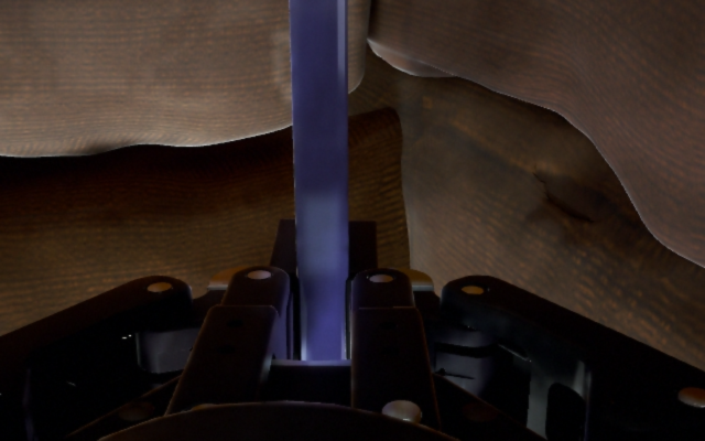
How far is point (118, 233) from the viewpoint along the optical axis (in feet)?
1.201

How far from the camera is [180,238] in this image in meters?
0.380

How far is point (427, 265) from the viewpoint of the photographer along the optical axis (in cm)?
40.2

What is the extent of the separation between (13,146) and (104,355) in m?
0.237

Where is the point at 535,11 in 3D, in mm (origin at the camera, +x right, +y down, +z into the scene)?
(66, -76, 306)

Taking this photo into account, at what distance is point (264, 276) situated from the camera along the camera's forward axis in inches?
6.50

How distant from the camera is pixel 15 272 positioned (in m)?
0.355

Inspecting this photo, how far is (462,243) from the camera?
367 millimetres

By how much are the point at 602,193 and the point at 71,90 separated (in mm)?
213

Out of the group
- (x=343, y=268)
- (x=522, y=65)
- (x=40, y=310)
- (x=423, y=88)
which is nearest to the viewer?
(x=343, y=268)

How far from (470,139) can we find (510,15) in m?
0.065

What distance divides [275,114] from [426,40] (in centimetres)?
7.4

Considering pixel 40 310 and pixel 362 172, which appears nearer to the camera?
pixel 40 310

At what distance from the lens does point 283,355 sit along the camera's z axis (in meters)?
0.156

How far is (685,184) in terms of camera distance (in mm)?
255

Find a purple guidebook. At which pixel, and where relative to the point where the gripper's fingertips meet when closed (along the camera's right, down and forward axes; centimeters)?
(315, 156), offset (-0.1, -2.2, -4.8)

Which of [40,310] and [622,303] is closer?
[622,303]

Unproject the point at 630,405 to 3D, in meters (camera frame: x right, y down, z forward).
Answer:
(0.041, 0.027, 0.125)
